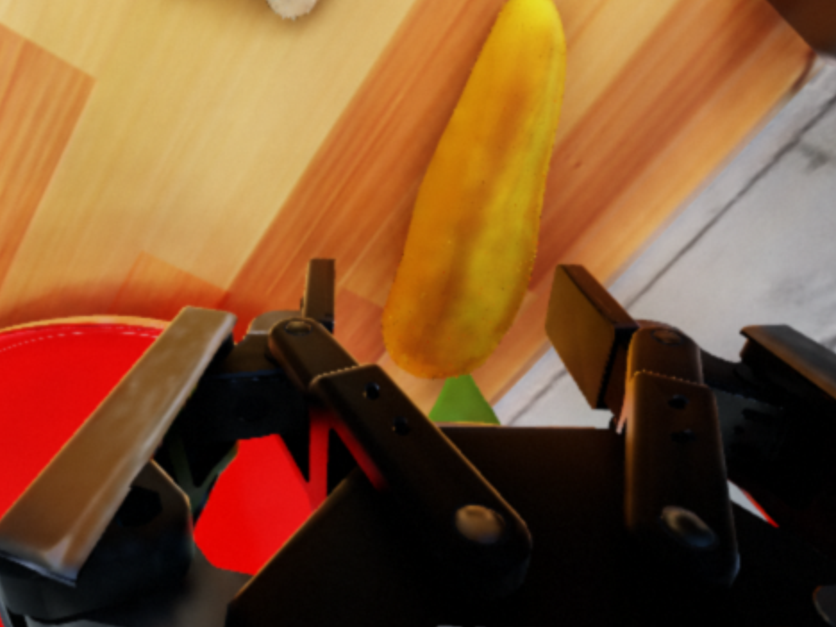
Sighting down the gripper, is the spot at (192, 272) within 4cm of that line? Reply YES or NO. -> NO
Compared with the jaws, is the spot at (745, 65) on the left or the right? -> right
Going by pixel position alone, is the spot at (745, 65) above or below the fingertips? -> above
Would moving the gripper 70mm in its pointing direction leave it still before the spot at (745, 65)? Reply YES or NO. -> NO
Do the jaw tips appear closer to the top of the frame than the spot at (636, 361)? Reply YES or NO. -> YES
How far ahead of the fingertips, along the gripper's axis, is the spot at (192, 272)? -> approximately 1.5cm
